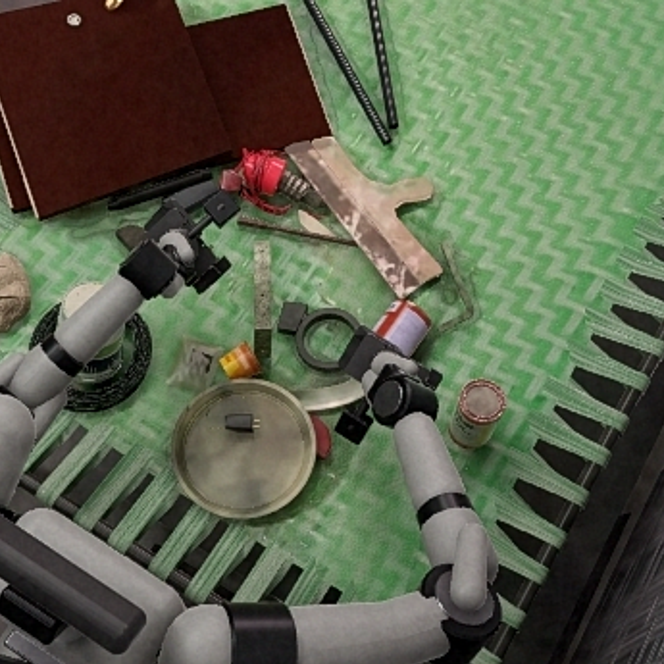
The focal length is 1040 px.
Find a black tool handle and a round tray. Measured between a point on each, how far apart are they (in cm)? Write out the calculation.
Black tool handle: pixel (124, 204), depth: about 172.0 cm
Round tray: pixel (201, 457), depth: about 158.5 cm
Difference in the image plane: about 42.8 cm
Depth difference = 172.0 - 158.5 = 13.5 cm
Distance = sqrt(difference in the image plane^2 + depth difference^2) = sqrt(42.8^2 + 13.5^2) = 44.9 cm
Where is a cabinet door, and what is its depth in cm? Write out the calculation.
Pixel: (93, 99)
Edges: (3, 121), (196, 57)
Span in pixels = sqrt((196 - 3)^2 + (121 - 57)^2) = 203 px
True span: about 34.4 cm
Depth = focal length * true span / span in pixels = 1040 * 34.4 / 203 = 176.2 cm
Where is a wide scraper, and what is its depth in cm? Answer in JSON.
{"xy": [341, 187], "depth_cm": 176.5}
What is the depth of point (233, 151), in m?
1.772
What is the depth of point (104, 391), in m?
1.596
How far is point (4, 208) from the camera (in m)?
1.711
